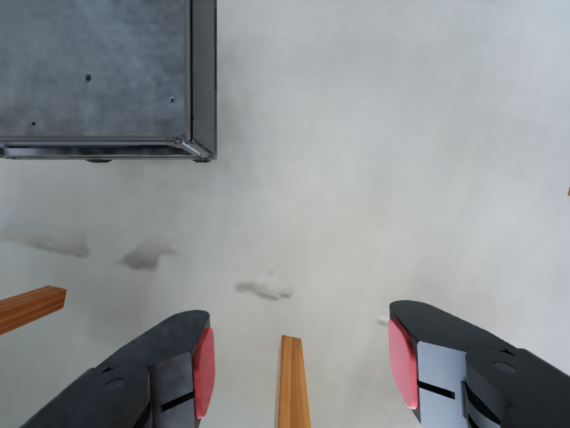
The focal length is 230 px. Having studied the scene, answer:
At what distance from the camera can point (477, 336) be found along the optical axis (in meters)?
0.100

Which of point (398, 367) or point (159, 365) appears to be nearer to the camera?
point (159, 365)

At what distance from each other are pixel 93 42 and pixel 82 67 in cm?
4.6

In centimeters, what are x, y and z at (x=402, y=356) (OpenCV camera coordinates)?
(5.6, 6.8, 11.1)

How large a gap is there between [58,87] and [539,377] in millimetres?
620

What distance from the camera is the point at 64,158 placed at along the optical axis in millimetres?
564

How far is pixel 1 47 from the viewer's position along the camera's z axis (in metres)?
0.390

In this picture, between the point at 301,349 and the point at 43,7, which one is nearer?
the point at 43,7

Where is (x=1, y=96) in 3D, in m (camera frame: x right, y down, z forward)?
(-0.477, -0.197, 0.391)

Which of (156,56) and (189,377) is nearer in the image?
(189,377)

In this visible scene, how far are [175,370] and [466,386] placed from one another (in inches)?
4.53

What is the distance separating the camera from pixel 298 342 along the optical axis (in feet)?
2.556

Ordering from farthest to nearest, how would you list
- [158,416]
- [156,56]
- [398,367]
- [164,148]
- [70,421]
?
[164,148], [156,56], [398,367], [158,416], [70,421]

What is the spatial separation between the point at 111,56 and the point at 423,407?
572 mm

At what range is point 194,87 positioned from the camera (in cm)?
42.8

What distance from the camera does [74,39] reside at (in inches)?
15.33

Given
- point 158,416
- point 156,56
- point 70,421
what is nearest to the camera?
point 70,421

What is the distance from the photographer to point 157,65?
0.389 m

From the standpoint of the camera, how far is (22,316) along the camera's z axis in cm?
68.0

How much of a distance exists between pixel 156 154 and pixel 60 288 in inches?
26.85

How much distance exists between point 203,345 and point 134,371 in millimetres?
31

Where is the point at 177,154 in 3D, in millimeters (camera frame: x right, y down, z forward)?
(-245, -134, 526)

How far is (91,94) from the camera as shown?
39.0 centimetres
